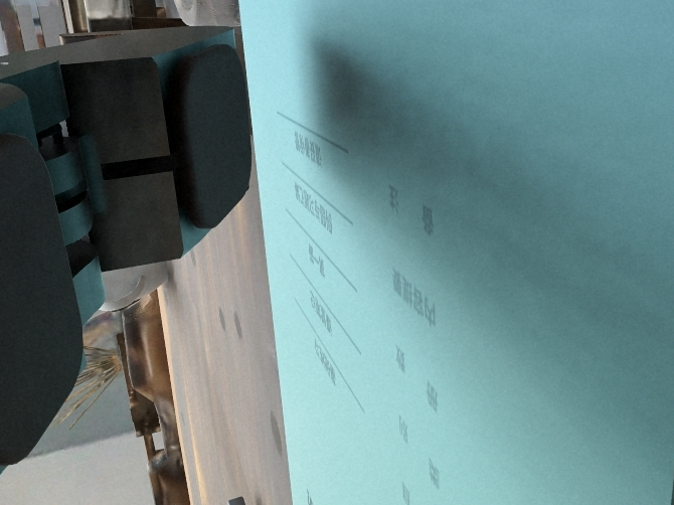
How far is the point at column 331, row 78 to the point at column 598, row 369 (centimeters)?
8.9 centimetres
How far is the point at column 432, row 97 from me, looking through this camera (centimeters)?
9.0 centimetres
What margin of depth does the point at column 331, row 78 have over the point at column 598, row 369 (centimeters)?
7.2 centimetres
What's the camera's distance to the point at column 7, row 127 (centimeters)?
6.8 centimetres
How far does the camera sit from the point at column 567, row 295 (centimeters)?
6.6 centimetres
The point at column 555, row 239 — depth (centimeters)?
6.7 centimetres
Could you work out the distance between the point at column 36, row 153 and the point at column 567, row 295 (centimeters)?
5.5 centimetres
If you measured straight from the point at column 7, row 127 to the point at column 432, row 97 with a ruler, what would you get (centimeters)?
5.1 centimetres
